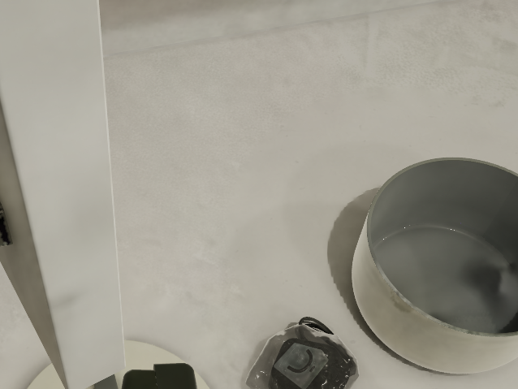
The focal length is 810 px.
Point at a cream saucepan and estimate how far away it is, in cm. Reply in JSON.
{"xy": [449, 283], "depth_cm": 85.9}
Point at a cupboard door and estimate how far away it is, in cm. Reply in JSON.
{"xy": [12, 147], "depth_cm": 14.1}
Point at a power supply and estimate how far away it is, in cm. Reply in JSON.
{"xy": [321, 380], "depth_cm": 74.2}
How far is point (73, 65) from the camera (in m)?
0.133
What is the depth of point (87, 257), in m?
0.182
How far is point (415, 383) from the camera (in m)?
0.803
